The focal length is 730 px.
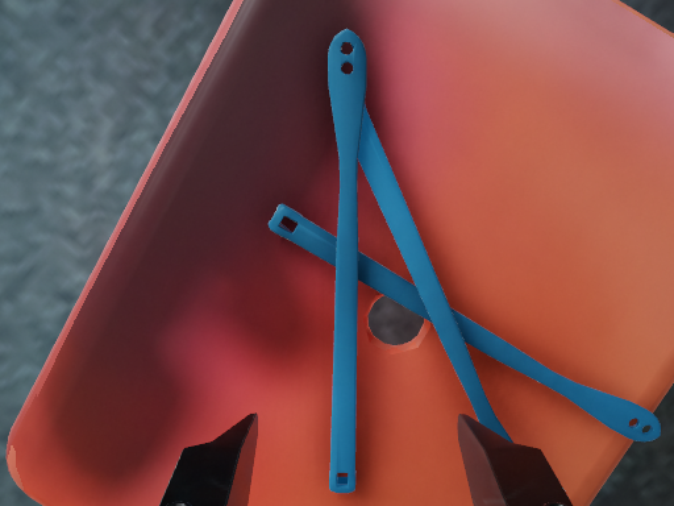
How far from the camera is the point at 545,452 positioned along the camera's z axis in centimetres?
23.5

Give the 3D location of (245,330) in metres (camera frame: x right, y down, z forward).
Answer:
(-0.029, 0.024, 0.228)

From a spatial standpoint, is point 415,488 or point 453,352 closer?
point 453,352

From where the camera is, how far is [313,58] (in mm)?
213

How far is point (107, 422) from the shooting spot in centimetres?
23.4

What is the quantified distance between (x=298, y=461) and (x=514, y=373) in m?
0.075

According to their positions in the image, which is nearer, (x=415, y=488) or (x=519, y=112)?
(x=519, y=112)

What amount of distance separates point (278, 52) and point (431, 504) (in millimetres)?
151

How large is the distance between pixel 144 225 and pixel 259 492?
9.4cm

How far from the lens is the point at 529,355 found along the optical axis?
9.01 inches

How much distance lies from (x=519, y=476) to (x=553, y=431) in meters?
0.095

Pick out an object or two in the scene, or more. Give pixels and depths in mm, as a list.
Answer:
- blue plastic strip (623,409): 229 mm

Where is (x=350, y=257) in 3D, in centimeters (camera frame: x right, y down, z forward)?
(0.4, 0.1, 21.1)

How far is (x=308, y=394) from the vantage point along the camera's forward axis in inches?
9.12

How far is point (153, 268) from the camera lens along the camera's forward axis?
0.224 m

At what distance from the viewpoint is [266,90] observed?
214 millimetres

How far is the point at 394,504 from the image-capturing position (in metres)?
0.238
